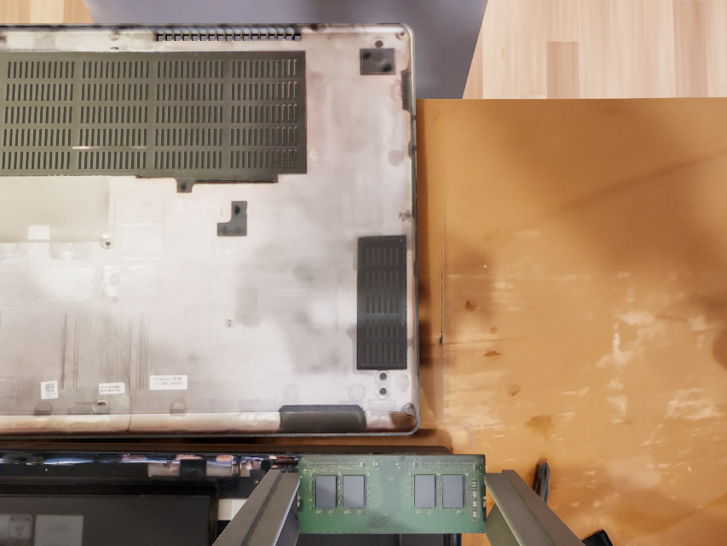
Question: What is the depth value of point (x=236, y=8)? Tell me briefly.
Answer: 35.4cm.

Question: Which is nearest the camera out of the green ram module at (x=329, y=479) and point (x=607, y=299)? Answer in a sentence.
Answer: It's the green ram module at (x=329, y=479).

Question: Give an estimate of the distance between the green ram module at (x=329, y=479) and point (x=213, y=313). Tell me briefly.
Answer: About 12.6cm.

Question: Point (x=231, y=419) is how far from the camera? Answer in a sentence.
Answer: I'd estimate 20.9cm.

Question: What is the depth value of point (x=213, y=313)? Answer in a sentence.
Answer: It's 21.4cm away.

